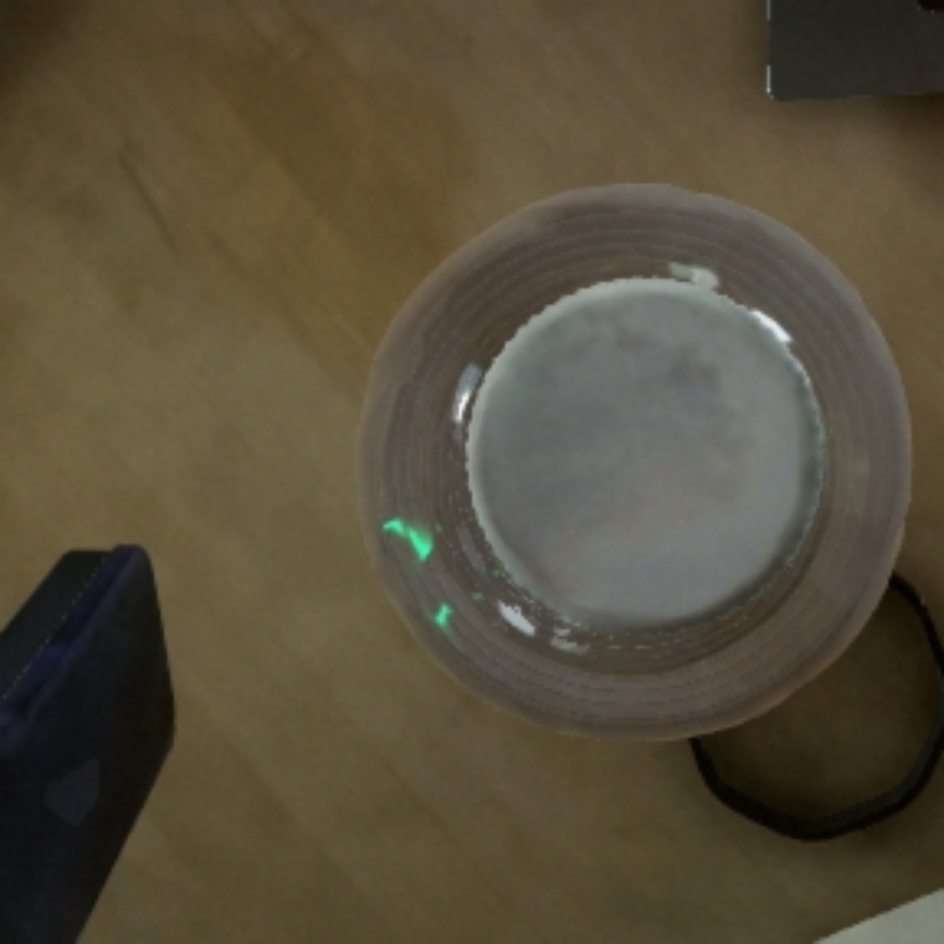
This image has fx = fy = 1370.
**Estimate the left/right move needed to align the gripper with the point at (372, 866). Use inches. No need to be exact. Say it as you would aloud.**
left by two inches

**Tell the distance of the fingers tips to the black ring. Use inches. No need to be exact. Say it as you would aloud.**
seven inches

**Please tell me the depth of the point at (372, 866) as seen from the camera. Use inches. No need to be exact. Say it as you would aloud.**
twelve inches

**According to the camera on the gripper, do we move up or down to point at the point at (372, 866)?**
down

